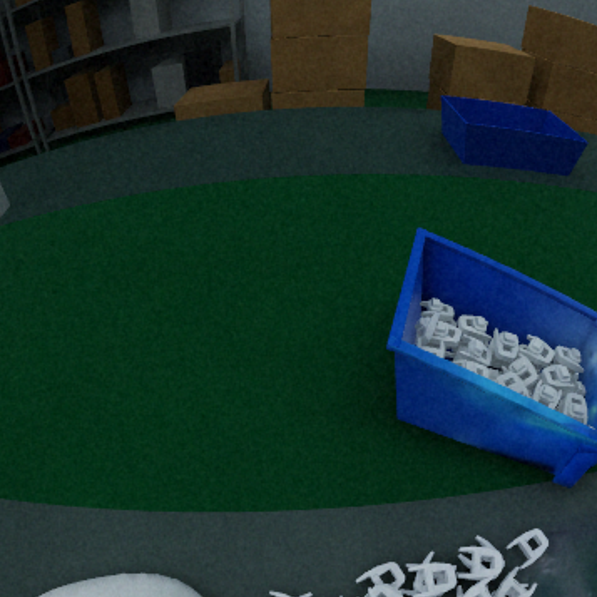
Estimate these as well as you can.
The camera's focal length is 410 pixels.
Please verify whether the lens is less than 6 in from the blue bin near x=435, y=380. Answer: nope
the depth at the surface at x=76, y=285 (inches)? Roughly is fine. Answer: 19
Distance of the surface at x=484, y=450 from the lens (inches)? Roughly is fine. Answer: 11
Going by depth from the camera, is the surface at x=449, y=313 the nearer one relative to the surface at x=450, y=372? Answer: nope
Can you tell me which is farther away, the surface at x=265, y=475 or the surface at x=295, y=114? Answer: surface at x=295, y=114
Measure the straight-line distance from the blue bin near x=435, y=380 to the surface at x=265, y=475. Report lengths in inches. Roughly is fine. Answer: 6
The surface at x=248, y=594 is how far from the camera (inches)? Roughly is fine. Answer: 9
